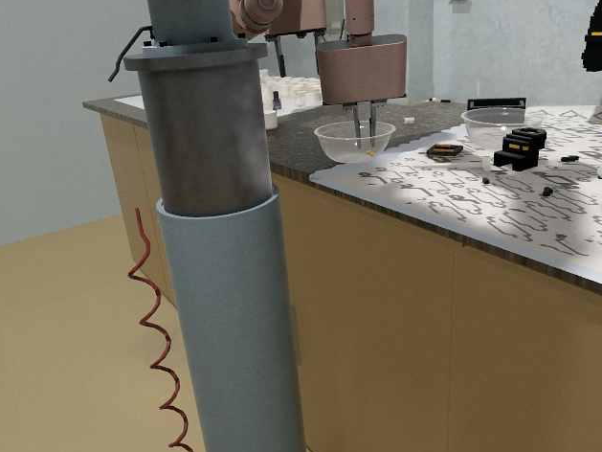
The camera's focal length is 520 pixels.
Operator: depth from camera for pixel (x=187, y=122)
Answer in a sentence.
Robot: The distance from the camera to pixel (x=187, y=122) is 0.638 m.
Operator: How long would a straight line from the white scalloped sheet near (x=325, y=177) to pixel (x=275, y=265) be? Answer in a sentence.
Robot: The straight-line distance between the white scalloped sheet near (x=325, y=177) and pixel (x=275, y=265) is 0.214 m.
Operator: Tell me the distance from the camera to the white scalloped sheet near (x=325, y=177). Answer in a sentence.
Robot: Along the camera's viewing axis, the white scalloped sheet near (x=325, y=177) is 0.889 m out.
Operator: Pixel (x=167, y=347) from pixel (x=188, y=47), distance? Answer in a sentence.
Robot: The direct distance between pixel (x=167, y=347) and pixel (x=188, y=47) works out to 0.418 m.
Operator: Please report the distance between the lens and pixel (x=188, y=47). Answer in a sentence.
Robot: The distance between the lens and pixel (x=188, y=47) is 0.615 m.
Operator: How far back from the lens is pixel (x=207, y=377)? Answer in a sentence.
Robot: Pixel (x=207, y=377) lies at roughly 0.785 m from the camera.
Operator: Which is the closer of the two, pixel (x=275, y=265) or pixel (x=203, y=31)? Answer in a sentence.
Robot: Measured from the camera, the closer of pixel (x=275, y=265) and pixel (x=203, y=31) is pixel (x=203, y=31).
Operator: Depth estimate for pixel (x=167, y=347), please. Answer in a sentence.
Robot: Pixel (x=167, y=347) appears at a camera distance of 0.762 m.
